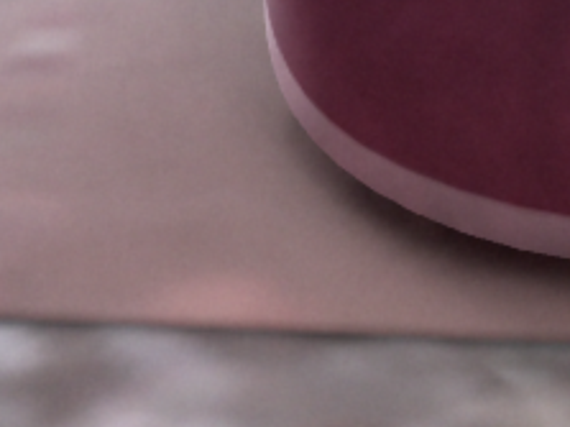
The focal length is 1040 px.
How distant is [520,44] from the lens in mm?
129

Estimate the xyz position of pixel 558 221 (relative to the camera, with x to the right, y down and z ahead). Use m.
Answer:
(0.038, 0.001, 0.141)

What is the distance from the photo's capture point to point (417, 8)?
13.6cm

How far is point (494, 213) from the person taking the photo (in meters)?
0.145

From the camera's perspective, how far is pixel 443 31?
0.135 metres

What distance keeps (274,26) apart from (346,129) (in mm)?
33

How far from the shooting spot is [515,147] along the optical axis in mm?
137

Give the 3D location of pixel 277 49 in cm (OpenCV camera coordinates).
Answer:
(-0.1, -2.9, 18.2)

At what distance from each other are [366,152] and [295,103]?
2.4 centimetres

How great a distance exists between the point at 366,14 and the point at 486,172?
0.028 m

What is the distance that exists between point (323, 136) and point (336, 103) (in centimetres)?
1.0

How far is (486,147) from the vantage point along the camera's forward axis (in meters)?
0.139

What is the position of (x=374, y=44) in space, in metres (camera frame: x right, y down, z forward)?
(0.012, -0.024, 0.144)

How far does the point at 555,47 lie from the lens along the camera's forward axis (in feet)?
0.419

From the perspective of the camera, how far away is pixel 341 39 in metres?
0.150

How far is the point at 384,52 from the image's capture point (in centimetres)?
14.3
